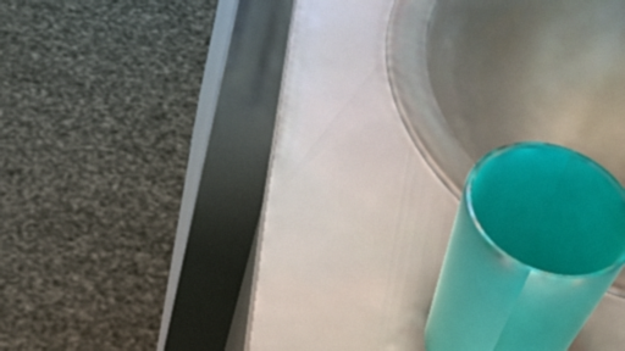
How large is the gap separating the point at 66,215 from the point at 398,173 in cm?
63.6

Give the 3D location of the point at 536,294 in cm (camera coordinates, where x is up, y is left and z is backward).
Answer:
(-2.6, -4.9, -37.4)

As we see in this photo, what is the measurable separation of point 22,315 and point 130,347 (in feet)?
0.219

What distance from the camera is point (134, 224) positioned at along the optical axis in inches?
42.23

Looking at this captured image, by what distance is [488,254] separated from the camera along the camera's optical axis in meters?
0.373

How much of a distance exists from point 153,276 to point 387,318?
0.636m

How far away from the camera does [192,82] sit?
1164mm

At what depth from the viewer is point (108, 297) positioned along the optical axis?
1032 millimetres

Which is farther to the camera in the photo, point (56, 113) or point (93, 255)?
point (56, 113)

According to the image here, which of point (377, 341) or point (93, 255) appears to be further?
point (93, 255)

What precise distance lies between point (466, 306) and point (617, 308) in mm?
67

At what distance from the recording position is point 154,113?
3.733ft

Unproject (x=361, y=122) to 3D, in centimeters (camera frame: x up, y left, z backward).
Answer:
(1.5, -1.4, -46.7)

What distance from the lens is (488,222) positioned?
16.15 inches

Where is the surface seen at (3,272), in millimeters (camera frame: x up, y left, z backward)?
(-59, 187, -1029)

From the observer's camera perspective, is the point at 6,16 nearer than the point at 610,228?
No

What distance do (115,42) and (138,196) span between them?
5.48 inches

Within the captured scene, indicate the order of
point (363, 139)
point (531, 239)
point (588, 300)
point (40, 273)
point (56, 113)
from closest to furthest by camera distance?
point (588, 300)
point (531, 239)
point (363, 139)
point (40, 273)
point (56, 113)

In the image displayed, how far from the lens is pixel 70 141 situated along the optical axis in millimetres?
1108

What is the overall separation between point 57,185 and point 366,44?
62.1 cm

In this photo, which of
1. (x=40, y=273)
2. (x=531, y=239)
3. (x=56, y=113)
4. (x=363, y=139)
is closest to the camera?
(x=531, y=239)

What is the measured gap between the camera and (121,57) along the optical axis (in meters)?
1.166

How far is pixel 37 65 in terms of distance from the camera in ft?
3.762
